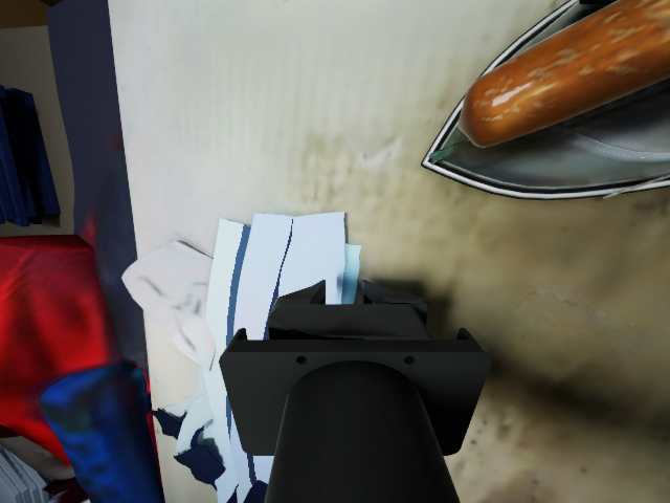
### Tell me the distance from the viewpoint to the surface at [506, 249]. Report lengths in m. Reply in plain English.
It's about 0.168m away.

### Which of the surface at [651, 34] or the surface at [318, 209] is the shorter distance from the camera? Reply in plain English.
Closer: the surface at [651, 34]

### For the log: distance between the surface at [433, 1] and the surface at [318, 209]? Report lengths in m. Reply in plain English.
0.179m or so.

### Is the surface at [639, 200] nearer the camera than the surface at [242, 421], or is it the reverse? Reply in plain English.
Looks like the surface at [242, 421].

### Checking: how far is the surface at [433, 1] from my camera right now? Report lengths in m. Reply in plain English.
Estimated at 0.152m.

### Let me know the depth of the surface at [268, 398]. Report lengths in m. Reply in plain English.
That's 0.083m.

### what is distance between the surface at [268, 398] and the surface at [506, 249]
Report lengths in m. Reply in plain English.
I get 0.198m.

